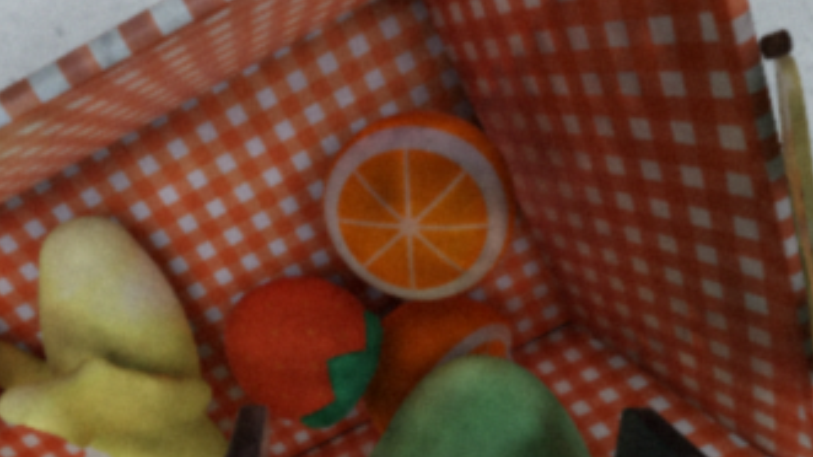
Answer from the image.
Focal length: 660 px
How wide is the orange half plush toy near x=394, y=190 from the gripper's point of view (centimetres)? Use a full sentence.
Width-wise, the orange half plush toy near x=394, y=190 comes in at 5.4 centimetres.
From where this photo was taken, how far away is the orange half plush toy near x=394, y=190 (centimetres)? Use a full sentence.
The orange half plush toy near x=394, y=190 lies at roughly 17.8 centimetres from the camera.
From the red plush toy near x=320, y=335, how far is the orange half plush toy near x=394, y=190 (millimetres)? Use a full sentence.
The actual distance between the red plush toy near x=320, y=335 and the orange half plush toy near x=394, y=190 is close to 46 millimetres.
